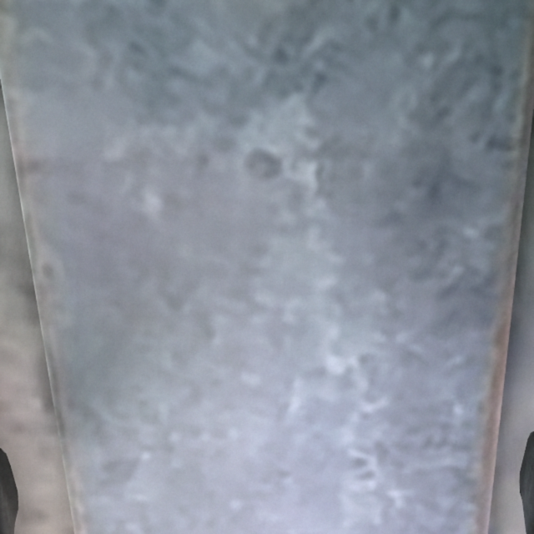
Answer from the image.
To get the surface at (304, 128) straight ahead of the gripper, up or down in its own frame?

Up.

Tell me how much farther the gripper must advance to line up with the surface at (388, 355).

1.4 centimetres.

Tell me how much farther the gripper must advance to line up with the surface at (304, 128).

2.0 centimetres.

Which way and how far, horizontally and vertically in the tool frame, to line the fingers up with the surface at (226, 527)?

0.8 centimetres left, then 2.4 centimetres down.

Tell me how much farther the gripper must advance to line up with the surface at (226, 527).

0.8 centimetres.

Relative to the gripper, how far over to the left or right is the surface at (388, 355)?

2.5 centimetres right.

